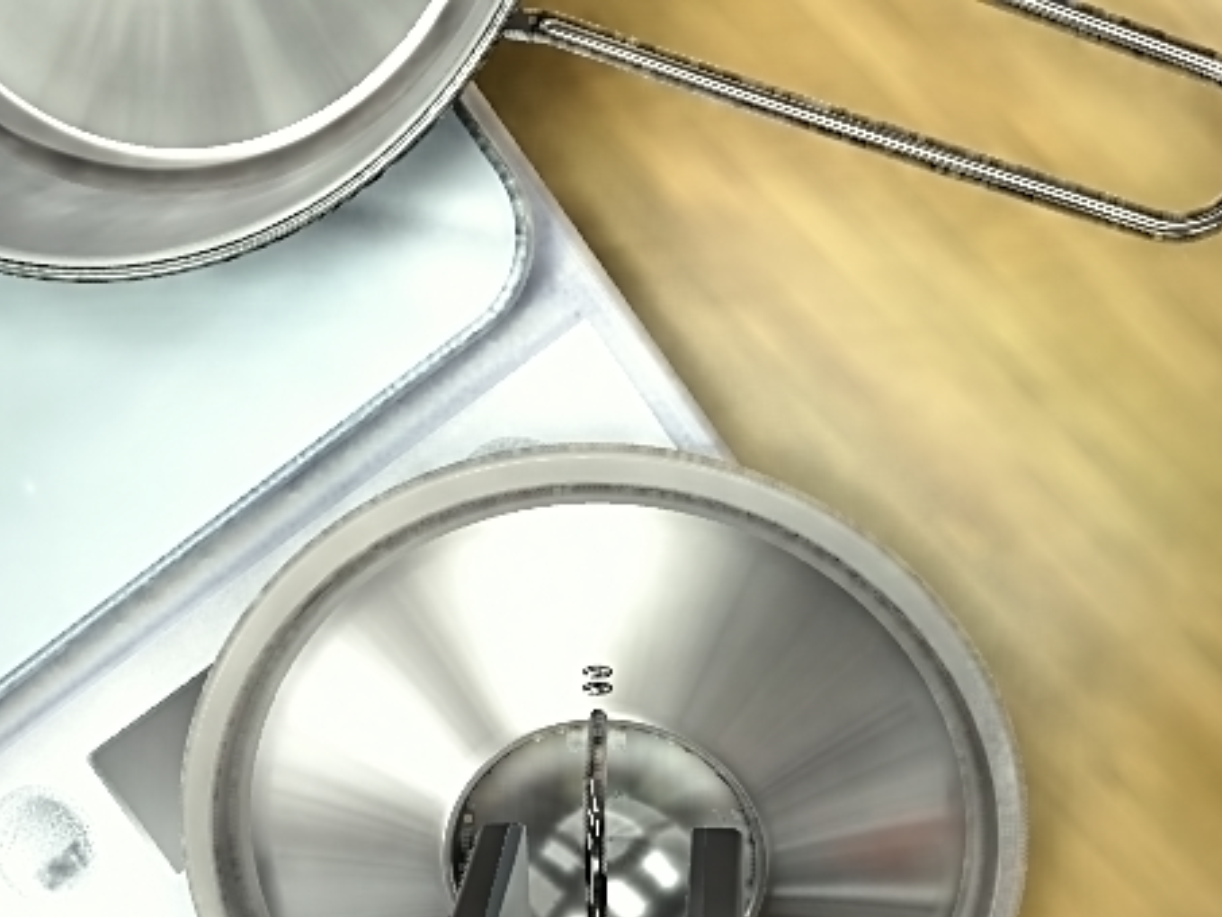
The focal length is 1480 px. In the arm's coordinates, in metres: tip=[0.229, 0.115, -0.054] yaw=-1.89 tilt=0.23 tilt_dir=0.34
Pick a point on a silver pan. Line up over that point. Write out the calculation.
Silver pan: pixel (244, 95)
Where the gripper would land: (632, 860)
Offset right in the picture ~ -0.047 m
Offset up in the picture ~ 0.109 m
Picture right, in the arm's axes = (cos(yaw), sin(yaw)) = (cos(-1.89), sin(-1.89)) = (-0.314, -0.949)
Picture up, in the arm's axes = (-sin(yaw), cos(yaw)) = (0.949, -0.314)
Move = offset right * picture right + offset up * picture up = -0.047 * (-0.314, -0.949) + 0.109 * (0.949, -0.314) = (0.118, 0.010) m
Target = tip + move = (0.229, 0.115) + (0.118, 0.010) = (0.347, 0.125) m
Distance to move = sqrt(0.118**2 + 0.010**2) = 0.118 m
Lined up before moving (within 0.02 m)? 0.118 >= 0.02, so no
